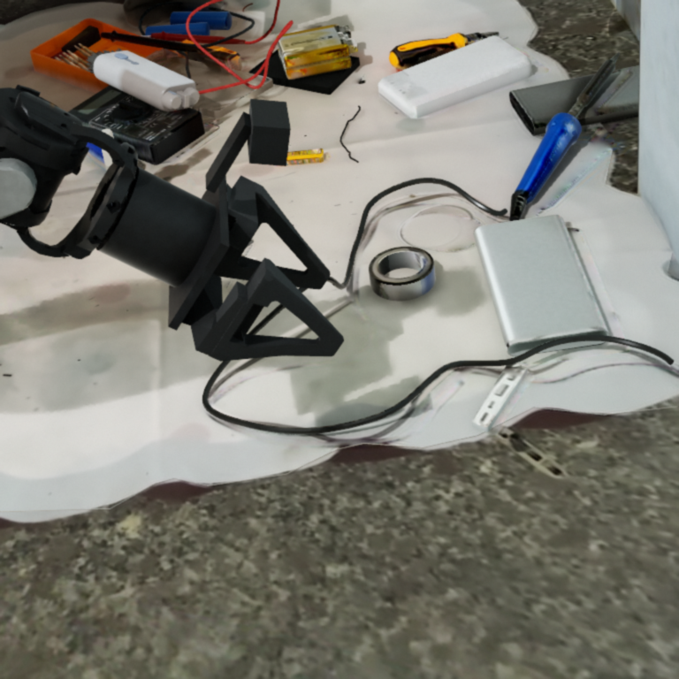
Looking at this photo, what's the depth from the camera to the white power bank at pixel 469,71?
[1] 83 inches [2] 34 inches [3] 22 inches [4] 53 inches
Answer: [4]
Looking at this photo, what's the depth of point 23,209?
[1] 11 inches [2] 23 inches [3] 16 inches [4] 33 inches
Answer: [4]
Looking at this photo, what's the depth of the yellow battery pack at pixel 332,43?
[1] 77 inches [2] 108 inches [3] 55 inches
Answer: [3]
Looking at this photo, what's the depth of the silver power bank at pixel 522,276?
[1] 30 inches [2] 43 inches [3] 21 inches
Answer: [2]
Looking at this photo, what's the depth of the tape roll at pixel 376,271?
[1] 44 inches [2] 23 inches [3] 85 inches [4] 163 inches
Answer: [1]
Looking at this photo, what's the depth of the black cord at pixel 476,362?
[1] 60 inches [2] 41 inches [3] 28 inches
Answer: [2]
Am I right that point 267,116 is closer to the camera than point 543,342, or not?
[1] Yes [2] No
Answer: [1]
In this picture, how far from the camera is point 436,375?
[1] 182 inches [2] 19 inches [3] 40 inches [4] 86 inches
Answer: [3]
